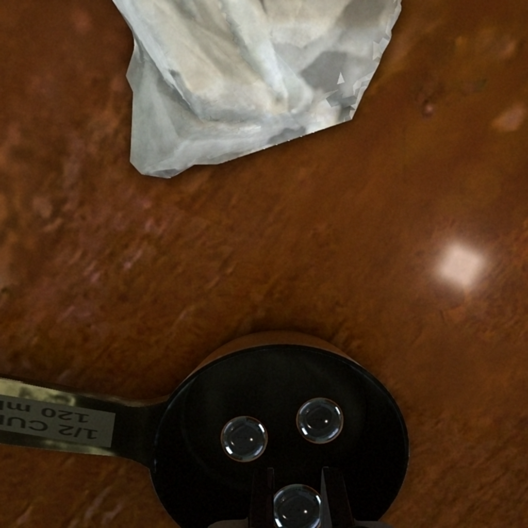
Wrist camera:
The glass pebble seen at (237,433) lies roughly 1.4in from the fingertips.
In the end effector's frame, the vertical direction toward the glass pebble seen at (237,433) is up.
